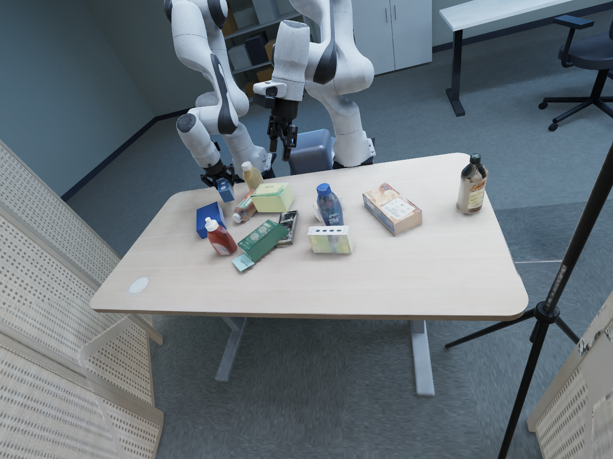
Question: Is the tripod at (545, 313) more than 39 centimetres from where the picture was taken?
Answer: Yes.

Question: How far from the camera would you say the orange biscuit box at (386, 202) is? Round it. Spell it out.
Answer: Ninety-eight centimetres.

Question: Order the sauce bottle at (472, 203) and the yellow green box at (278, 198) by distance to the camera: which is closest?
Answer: The sauce bottle.

